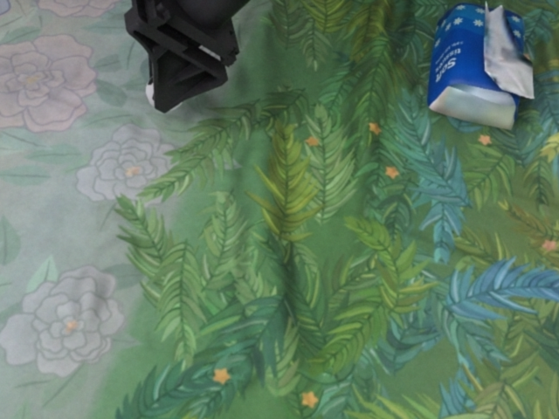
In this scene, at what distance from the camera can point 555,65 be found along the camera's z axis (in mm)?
880

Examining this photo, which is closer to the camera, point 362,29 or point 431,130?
point 431,130

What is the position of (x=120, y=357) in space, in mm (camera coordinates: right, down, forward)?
(-123, 115, 671)

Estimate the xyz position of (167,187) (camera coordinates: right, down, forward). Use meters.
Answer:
(-0.101, -0.020, 0.778)

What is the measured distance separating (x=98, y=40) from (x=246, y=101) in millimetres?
172

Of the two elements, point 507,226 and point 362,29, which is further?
point 362,29

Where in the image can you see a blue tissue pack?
[485,45]

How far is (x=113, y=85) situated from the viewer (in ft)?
2.78

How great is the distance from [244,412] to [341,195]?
9.02 inches

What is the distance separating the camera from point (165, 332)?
688mm

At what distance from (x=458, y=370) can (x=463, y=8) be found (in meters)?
0.40

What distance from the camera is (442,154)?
0.83m

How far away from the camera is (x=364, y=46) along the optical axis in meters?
0.90

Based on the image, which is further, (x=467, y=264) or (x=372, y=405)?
(x=467, y=264)

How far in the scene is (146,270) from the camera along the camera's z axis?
0.72 metres

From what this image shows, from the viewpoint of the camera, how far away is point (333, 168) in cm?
80.9

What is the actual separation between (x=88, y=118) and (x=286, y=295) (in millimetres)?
264

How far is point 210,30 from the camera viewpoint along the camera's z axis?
0.69m
